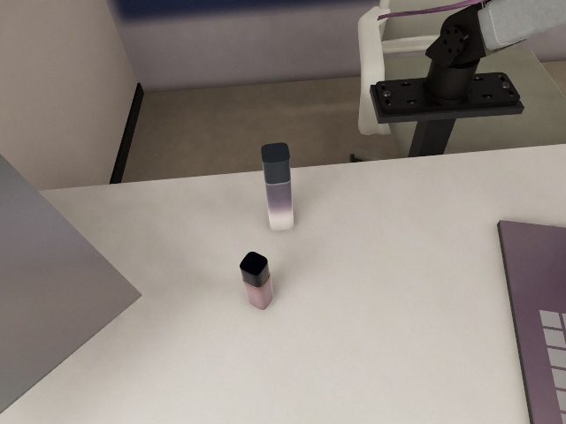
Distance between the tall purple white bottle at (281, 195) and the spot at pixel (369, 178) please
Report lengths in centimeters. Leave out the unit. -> 15.6
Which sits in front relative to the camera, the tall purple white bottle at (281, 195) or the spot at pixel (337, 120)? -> tall purple white bottle at (281, 195)
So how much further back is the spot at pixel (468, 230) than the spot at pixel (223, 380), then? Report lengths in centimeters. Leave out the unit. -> 9.4
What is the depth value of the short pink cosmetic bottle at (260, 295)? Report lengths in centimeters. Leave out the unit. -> 42.5
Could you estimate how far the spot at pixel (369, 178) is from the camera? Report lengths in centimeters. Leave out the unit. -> 56.3
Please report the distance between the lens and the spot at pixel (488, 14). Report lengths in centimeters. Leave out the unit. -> 48.4
